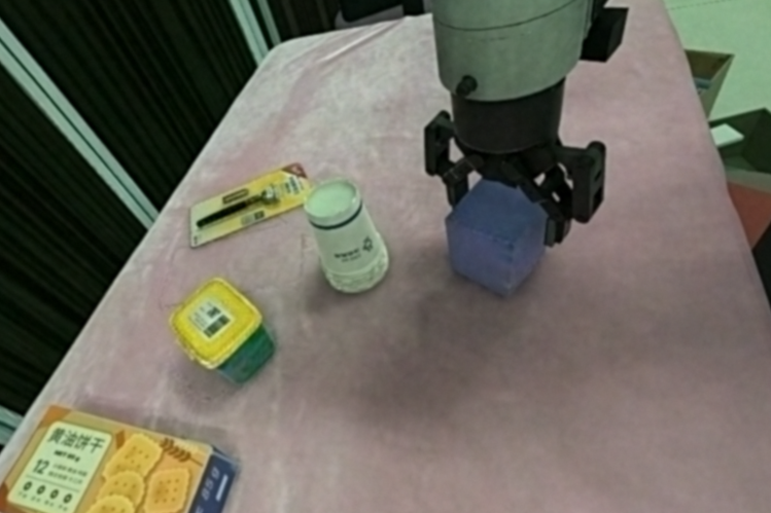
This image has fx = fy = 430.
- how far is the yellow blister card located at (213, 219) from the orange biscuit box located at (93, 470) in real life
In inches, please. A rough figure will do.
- 14 inches
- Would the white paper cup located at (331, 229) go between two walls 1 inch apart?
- Nope
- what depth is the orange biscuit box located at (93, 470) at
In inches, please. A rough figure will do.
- 15 inches
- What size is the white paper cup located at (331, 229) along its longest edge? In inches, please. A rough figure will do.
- 4 inches
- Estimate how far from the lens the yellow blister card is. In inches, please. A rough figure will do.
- 24 inches
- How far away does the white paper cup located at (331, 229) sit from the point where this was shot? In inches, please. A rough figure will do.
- 16 inches
